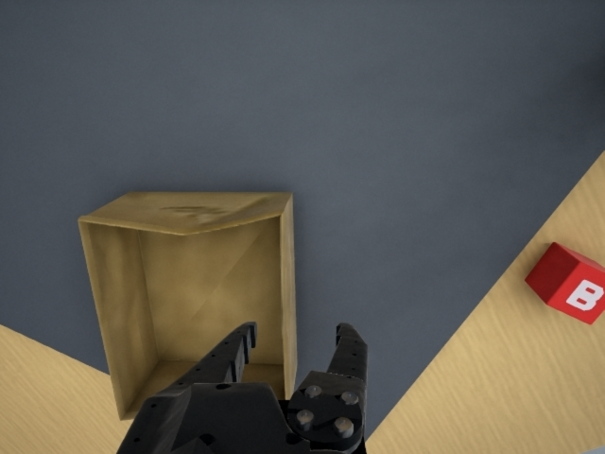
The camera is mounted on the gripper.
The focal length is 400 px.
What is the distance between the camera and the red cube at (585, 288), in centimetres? 21.8
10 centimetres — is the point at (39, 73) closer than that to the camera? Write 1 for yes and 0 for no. 0
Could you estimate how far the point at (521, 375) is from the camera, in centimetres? 27.6
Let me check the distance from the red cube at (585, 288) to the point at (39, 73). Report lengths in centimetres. 32.6
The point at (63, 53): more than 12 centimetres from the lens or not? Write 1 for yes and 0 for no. 1
